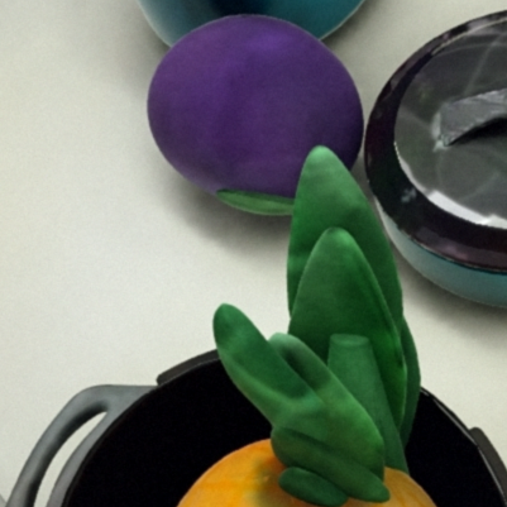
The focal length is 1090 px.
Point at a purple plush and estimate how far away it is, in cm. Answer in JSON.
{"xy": [223, 133], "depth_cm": 37.8}
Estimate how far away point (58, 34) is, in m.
0.499
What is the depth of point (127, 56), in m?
0.481
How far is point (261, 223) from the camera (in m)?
0.417
